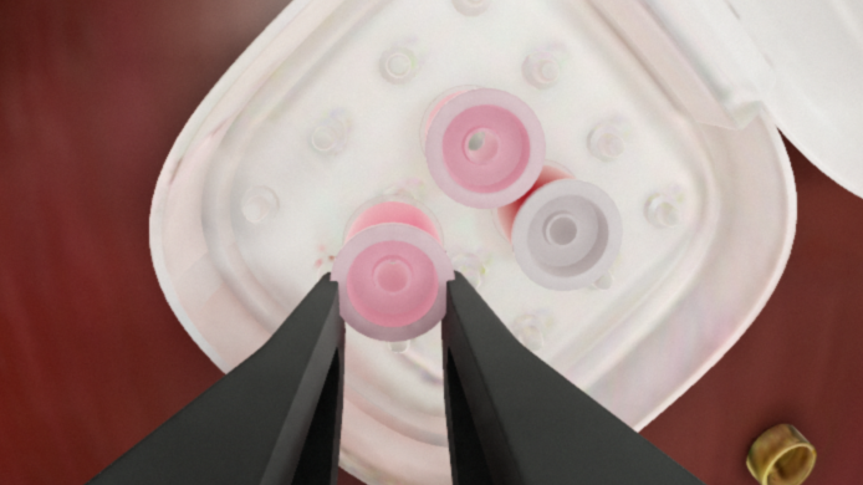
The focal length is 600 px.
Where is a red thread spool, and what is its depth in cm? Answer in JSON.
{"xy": [570, 231], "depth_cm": 12.3}
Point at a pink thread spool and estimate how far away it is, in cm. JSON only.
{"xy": [406, 240], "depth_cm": 10.6}
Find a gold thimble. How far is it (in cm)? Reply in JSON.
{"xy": [786, 448], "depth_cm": 15.4}
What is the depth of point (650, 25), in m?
0.106
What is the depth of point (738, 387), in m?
0.161
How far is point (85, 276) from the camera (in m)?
0.145
